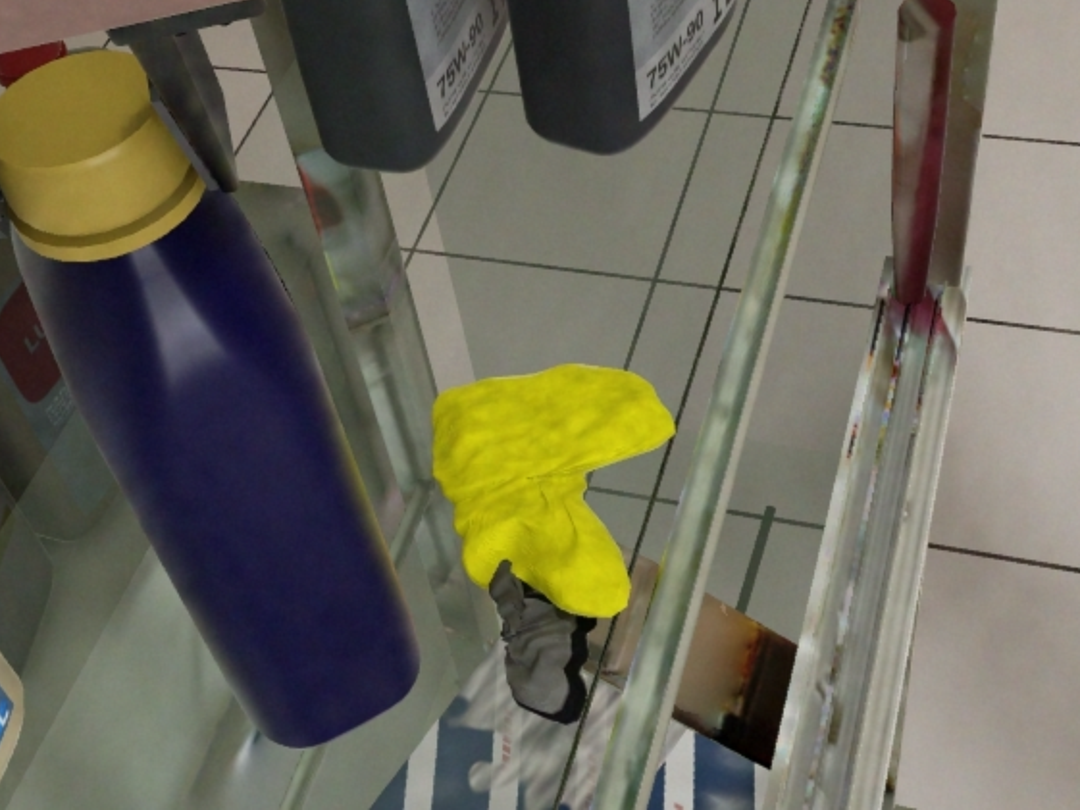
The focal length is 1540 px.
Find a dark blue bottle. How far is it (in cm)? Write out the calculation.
Pixel: (212, 503)
Endpoints: (127, 500), (336, 410)
Apparent size = √((336 - 127)² + (500 - 410)²) = 228 px
True size ≈ 5.6 cm
Depth = focal length × true size / apparent size = 1540 × 5.6 / 228 = 37.8 cm
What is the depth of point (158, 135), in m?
0.33
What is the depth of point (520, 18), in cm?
60.0
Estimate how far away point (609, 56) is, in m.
0.60
